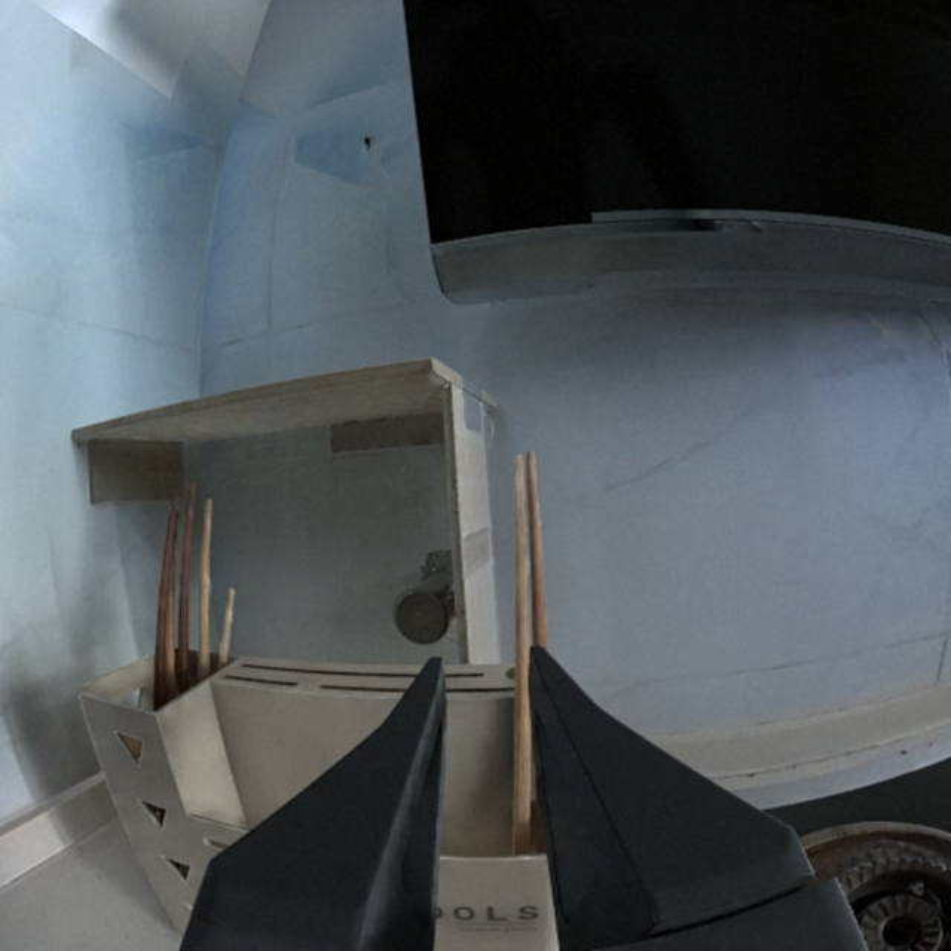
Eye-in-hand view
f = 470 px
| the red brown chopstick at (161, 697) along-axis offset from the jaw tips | 6.3 centimetres |
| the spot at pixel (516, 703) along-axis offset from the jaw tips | 4.5 centimetres |
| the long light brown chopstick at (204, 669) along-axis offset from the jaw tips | 8.1 centimetres |
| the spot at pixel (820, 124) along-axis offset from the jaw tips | 17.2 centimetres |
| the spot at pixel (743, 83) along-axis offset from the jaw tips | 18.5 centimetres |
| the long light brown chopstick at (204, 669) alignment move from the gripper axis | left: 15.0 centimetres, down: 9.4 centimetres |
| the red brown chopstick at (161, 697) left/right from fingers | left: 17.6 centimetres |
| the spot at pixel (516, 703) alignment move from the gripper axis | right: 1.4 centimetres, down: 6.4 centimetres |
